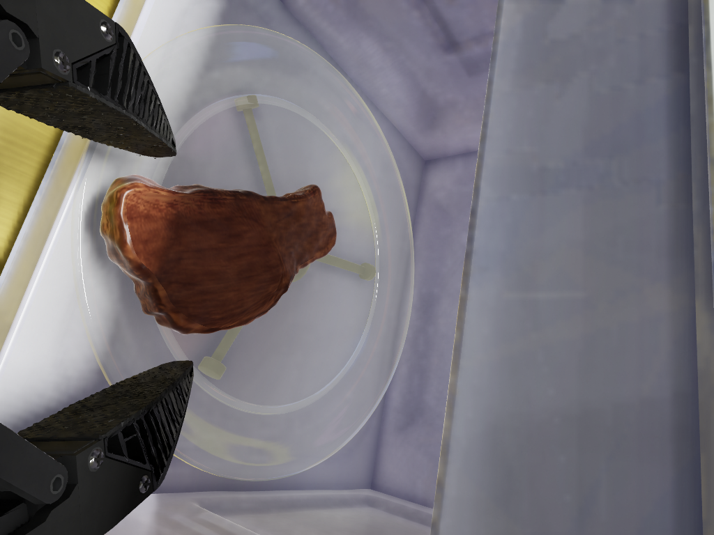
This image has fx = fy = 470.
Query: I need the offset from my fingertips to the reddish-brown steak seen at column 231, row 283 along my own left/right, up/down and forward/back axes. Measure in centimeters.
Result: Should be 1.4 cm to the right, 1.1 cm down and 1.3 cm forward.
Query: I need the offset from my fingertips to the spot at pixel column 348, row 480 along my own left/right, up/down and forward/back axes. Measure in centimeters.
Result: Should be 5.3 cm to the right, 15.4 cm down and 11.9 cm forward.
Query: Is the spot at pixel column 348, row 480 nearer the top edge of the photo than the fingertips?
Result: No.
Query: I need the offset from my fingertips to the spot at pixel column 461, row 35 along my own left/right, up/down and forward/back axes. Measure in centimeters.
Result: Should be 12.6 cm to the right, 14.1 cm up and 12.1 cm forward.
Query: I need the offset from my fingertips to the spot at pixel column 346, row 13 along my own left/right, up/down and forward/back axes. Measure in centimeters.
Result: Should be 5.4 cm to the right, 15.0 cm up and 10.3 cm forward.
